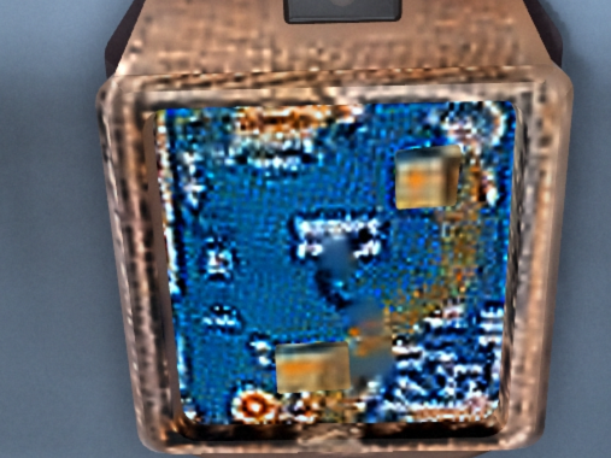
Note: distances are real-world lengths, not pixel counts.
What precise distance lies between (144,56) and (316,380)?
0.035 metres

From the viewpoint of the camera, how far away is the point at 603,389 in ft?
0.323

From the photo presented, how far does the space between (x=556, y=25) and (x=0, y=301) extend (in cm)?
6.3

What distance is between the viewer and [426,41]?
7.6 centimetres

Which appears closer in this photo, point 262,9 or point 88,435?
point 262,9

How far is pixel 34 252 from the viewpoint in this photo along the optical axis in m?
0.094

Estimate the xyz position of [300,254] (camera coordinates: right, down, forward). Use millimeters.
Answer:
(0, 2, 84)

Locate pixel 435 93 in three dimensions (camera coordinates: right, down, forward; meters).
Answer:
(0.011, -0.011, 0.075)

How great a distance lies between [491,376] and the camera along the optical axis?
0.089 meters

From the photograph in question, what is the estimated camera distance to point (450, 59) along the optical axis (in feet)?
0.250

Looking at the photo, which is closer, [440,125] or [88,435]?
[440,125]

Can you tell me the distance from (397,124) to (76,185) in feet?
0.110

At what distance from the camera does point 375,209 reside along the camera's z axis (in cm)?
8.2

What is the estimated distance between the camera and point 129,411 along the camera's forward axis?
0.332ft

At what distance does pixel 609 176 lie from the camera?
0.291 ft

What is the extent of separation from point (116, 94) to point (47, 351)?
35 millimetres
